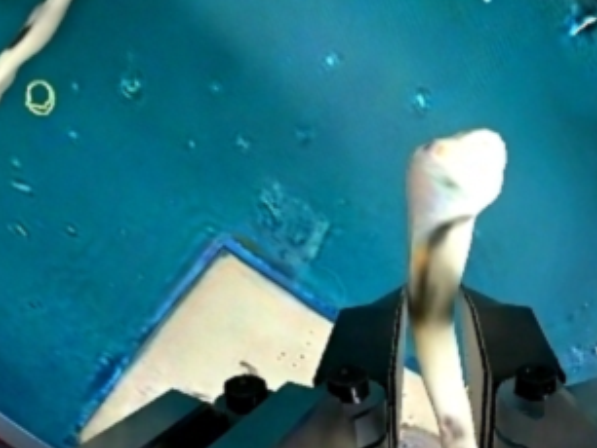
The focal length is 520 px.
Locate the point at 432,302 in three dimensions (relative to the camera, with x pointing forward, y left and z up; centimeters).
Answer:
(11.8, -3.0, -1.9)

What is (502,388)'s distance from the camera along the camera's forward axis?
0.063m

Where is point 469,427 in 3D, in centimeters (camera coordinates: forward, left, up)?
(12.0, -4.0, -5.3)

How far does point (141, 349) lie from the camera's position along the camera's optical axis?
0.248 m

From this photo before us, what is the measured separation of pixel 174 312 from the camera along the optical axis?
0.241 metres

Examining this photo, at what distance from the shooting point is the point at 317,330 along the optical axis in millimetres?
248

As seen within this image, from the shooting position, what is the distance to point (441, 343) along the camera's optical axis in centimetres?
11.8

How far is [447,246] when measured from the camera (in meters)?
0.116

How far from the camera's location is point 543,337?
0.078 m

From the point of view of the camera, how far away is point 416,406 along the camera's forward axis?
27.1 cm

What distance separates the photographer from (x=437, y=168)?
0.370 ft

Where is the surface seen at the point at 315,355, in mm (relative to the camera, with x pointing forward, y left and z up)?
(253, -6, -65)
